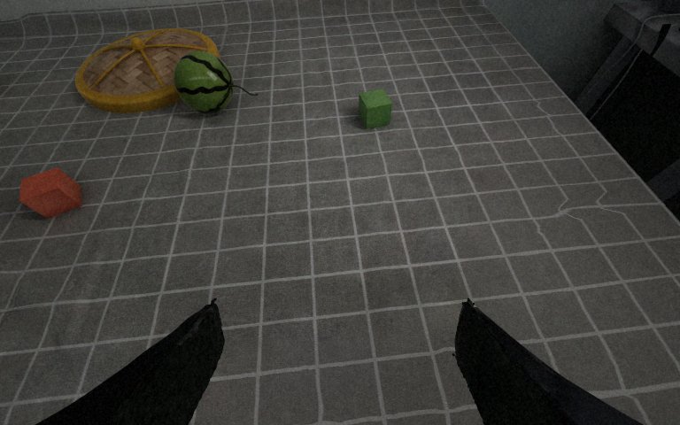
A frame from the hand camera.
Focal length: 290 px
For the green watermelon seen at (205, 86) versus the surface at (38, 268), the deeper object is the green watermelon seen at (205, 86).
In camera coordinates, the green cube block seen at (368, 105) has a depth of 36.6 centimetres.
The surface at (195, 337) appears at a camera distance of 9.5 centimetres.
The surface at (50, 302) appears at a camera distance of 26.5 centimetres.
